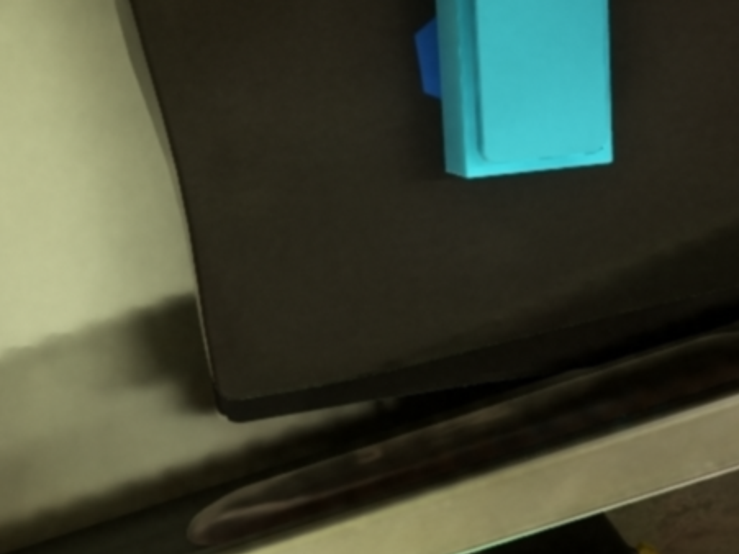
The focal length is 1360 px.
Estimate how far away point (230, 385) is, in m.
0.32
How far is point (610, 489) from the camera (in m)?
0.29
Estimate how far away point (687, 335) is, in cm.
34.4
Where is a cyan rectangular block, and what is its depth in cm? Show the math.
Location: (546, 40)
Edge pixels: (441, 69), (609, 64)
Apparent size = √((609 − 441)² + (69 − 64)²) = 168 px
Real size ≈ 3.6 cm
Depth = focal length × real size / apparent size = 1360 × 3.6 / 168 = 29.1 cm
